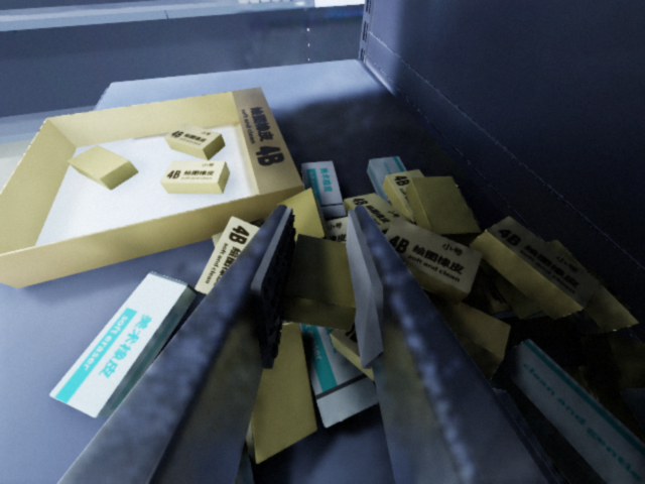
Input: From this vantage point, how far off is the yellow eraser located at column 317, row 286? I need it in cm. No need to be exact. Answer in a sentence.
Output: By my estimate, the yellow eraser located at column 317, row 286 is 7 centimetres from the camera.
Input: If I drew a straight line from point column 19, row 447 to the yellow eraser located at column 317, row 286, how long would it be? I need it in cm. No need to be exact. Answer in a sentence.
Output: A straight line from point column 19, row 447 to the yellow eraser located at column 317, row 286 would be 13 centimetres long.
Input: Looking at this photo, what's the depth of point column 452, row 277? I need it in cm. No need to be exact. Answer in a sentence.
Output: Relative to the camera, point column 452, row 277 sits at a depth of 8 centimetres.
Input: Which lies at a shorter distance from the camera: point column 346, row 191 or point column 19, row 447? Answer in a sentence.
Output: Of point column 346, row 191 and point column 19, row 447, the lower depth value goes to point column 19, row 447.
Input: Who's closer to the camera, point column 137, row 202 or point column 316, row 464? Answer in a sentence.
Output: In the comparison between point column 137, row 202 and point column 316, row 464, the closer to the camera is point column 316, row 464.
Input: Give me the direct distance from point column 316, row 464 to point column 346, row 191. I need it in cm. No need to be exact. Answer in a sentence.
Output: Point column 316, row 464 and point column 346, row 191 are 14 centimetres apart.
